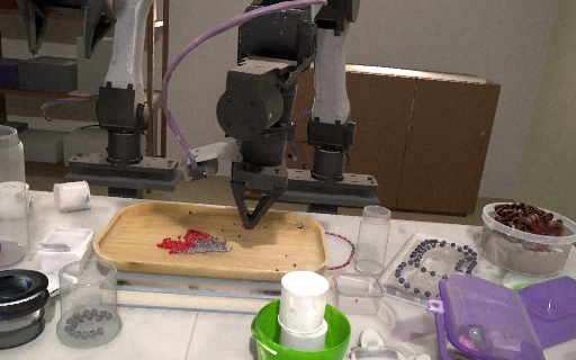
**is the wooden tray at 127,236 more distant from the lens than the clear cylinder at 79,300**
Yes

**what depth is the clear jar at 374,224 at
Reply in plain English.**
Estimated at 751 millimetres.

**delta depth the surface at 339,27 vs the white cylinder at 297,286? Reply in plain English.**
It's 292 millimetres farther away.

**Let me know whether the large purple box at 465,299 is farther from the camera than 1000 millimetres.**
No

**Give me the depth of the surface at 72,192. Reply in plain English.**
Its depth is about 879 millimetres.

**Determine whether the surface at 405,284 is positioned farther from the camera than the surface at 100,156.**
No

